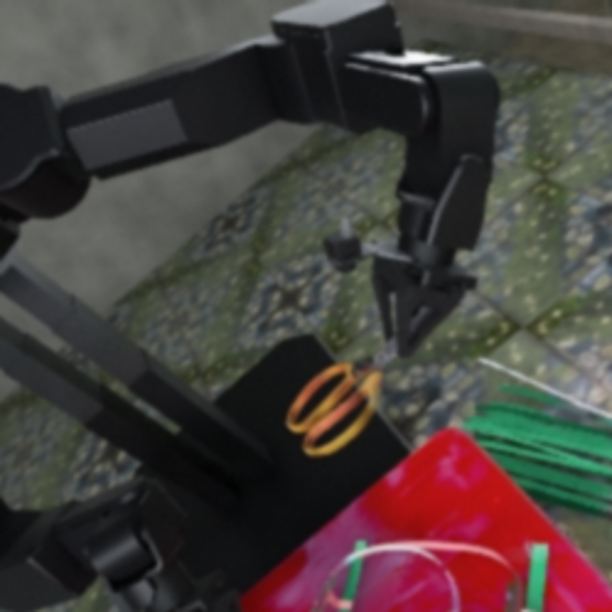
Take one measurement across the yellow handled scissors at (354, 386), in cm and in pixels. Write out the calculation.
Actual size ≈ 12.6 cm
Endpoints: (307, 434), (395, 346)
Size in pixels = √((395 − 307)² + (434 − 346)²) = 124 px
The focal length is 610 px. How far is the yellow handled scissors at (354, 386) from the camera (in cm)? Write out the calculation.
Depth = focal length × actual size / size in pixels = 610 × 12.6 / 124 = 62.0 cm
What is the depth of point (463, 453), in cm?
72.4
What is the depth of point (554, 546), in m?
0.605
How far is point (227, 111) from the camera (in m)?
0.707
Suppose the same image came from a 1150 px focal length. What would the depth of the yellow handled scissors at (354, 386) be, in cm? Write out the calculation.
Depth = focal length × actual size / size in pixels = 1150 × 12.6 / 124 = 116.9 cm
